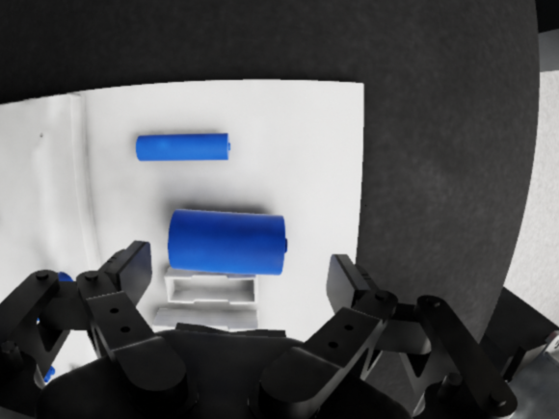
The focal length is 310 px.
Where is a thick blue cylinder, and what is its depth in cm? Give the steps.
Location: (189, 250)
Edge pixels: (167, 239), (288, 246)
Size in pixels = √((288 − 167)² + (246 − 239)²) = 121 px
Actual size ≈ 5.9 cm
Distance = focal length × actual size / size in pixels = 310 × 5.9 / 121 = 15.1 cm
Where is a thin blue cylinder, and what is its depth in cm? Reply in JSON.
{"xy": [177, 143], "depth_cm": 15.5}
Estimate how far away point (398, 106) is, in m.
0.177
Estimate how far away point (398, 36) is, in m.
0.169
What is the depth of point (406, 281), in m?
0.199
